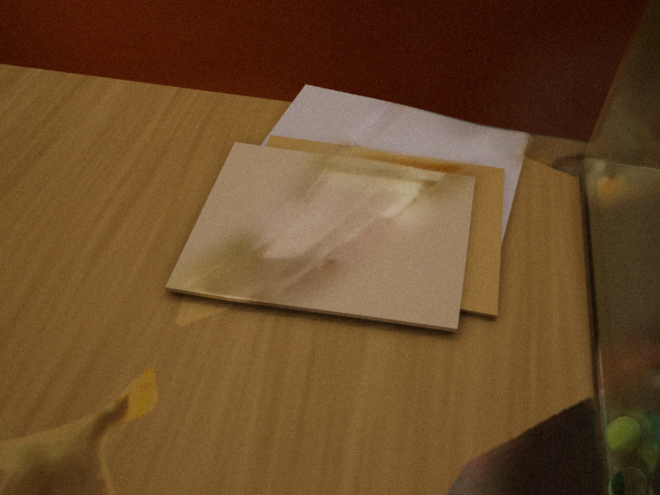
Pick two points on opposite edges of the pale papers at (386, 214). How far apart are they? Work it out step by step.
Real span ≈ 16.6 cm
Edges: (214, 183), (503, 235)
Span in the image = √((503 - 214)² + (235 - 183)²) = 294 px
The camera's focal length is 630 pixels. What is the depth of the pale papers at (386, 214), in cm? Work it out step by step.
Depth = focal length × real span / span in the image = 630 × 16.6 / 294 = 35.6 cm
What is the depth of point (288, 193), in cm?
36.3
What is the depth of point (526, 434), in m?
0.271
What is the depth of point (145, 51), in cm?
139.5
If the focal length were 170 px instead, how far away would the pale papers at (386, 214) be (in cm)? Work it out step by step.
Depth = focal length × real span / span in the image = 170 × 16.6 / 294 = 9.6 cm
